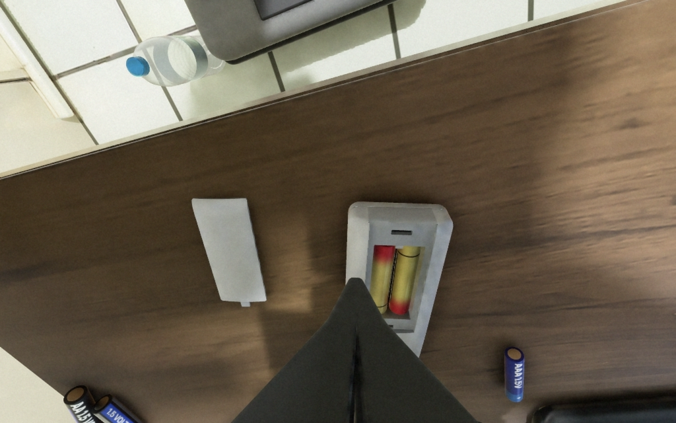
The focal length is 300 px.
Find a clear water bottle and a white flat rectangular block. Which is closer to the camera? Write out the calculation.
Clear water bottle: at (168, 63), depth ~ 54.4 cm
White flat rectangular block: at (230, 217), depth ~ 14.3 cm
Comparison: 14.3 < 54.4
Answer: white flat rectangular block
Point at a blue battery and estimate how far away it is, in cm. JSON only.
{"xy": [515, 366], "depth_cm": 17.8}
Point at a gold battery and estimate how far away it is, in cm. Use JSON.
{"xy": [399, 299], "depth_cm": 14.6}
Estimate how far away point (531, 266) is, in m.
0.153
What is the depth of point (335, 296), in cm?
17.0
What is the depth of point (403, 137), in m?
0.123
